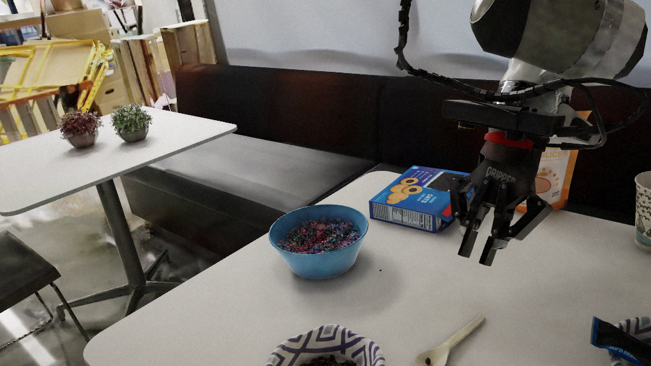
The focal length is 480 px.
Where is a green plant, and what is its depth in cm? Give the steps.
Pixel: (131, 126)
Opposite edges: (113, 112), (148, 131)
Apparent span = √((148 - 113)² + (131 - 112)²) = 40 px
True span ≈ 13.9 cm
Depth = focal length · true span / apparent span = 480 · 13.9 / 40 = 166.8 cm
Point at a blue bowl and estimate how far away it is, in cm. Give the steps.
Pixel: (325, 266)
Opposite edges: (270, 241), (363, 241)
Apparent span = 363 - 270 = 93 px
True span ≈ 16.0 cm
Depth = focal length · true span / apparent span = 480 · 16.0 / 93 = 82.6 cm
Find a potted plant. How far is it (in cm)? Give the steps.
Pixel: (82, 130)
Opposite edges: (68, 142), (89, 111)
Apparent span = √((89 - 68)² + (142 - 111)²) = 37 px
True span ≈ 13.2 cm
Depth = focal length · true span / apparent span = 480 · 13.2 / 37 = 171.2 cm
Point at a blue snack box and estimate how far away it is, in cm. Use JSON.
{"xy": [421, 189], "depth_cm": 98.3}
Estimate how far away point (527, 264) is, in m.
0.784
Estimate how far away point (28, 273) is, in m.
1.501
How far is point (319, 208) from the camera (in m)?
0.915
